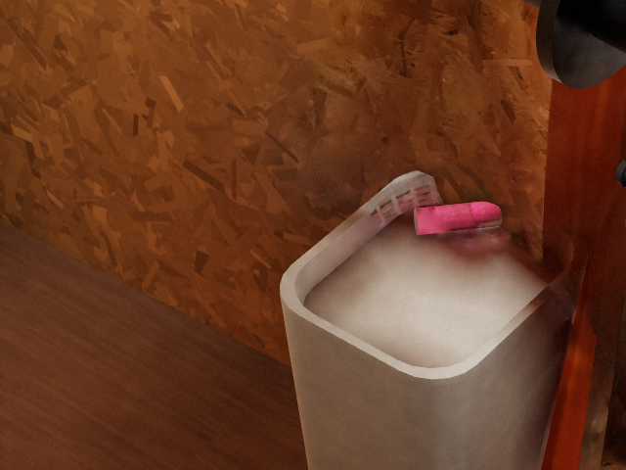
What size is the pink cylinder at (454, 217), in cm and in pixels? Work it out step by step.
Real span ≈ 10.3 cm
Edge pixels: (414, 221), (501, 213)
Span in the image = sqrt((501 - 414)^2 + (221 - 213)^2) = 87 px
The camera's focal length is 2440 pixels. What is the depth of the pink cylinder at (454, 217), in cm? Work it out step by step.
Distance = focal length * real span / span in the image = 2440 * 10.3 / 87 = 288.9 cm
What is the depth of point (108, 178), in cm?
329.2
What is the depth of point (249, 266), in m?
3.210
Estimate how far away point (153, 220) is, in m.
3.284
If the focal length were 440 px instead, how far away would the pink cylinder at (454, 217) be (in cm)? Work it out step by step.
Distance = focal length * real span / span in the image = 440 * 10.3 / 87 = 52.1 cm
